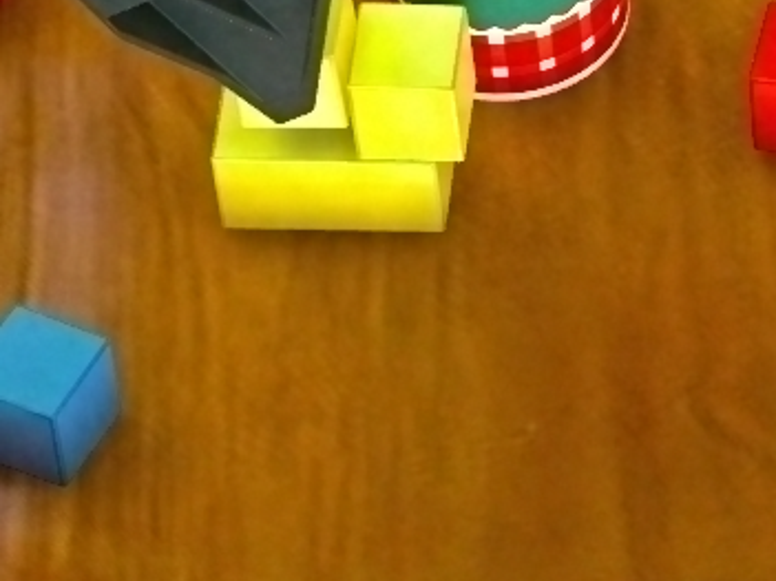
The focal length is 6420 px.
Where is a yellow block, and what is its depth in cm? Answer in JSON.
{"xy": [432, 80], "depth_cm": 168.5}
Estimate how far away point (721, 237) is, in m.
1.722
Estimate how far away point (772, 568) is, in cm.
164.6
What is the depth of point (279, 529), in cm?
166.1
